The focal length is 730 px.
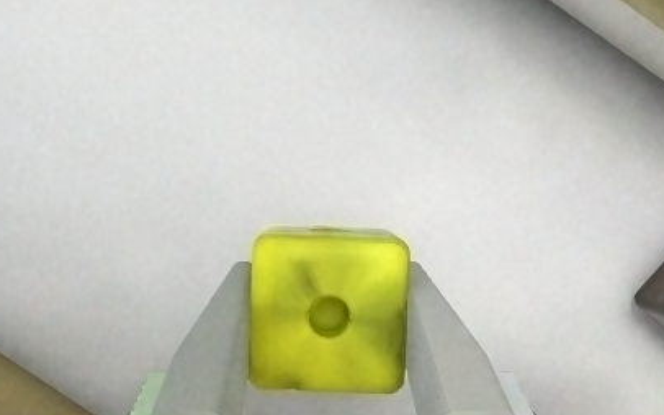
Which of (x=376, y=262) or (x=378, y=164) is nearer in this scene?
(x=376, y=262)

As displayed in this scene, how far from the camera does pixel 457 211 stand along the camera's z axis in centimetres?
26.5

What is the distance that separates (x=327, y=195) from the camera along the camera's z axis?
0.263 meters

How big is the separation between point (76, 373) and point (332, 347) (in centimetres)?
14.1

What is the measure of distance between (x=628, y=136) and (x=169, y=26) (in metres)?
0.169

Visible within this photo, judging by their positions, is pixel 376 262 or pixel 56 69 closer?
pixel 376 262

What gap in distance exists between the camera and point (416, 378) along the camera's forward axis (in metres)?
0.147

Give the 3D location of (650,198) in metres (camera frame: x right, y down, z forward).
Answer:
(0.115, -0.003, 0.268)

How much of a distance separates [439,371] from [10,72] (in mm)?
200

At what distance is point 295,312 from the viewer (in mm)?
159

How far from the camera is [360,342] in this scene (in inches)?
6.30

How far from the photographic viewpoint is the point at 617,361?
0.886 feet

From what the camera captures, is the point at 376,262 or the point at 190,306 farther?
the point at 190,306

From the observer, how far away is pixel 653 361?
0.888ft

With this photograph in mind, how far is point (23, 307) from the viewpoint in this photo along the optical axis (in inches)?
10.26

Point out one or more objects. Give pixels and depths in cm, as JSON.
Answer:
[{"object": "yellow block", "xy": [331, 276], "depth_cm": 15.9}]

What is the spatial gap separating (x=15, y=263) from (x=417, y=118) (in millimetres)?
153

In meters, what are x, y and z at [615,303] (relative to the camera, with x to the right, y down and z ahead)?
(0.103, 0.035, 0.269)
